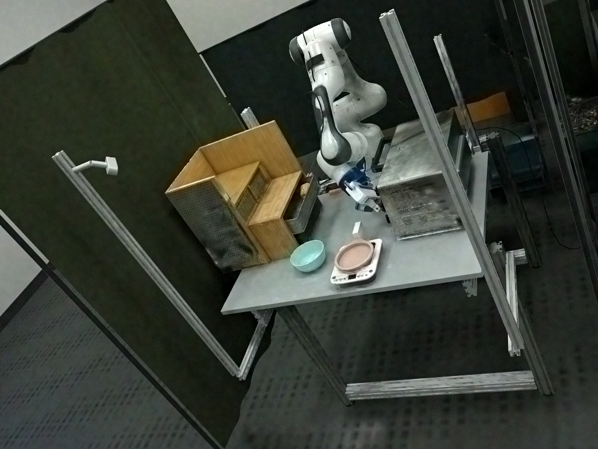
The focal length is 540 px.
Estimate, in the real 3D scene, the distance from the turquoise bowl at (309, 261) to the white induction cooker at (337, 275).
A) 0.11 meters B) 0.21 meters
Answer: B
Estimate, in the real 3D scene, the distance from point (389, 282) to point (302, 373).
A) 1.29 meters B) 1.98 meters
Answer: A
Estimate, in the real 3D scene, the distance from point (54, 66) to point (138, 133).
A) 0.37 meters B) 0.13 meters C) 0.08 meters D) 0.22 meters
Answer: A
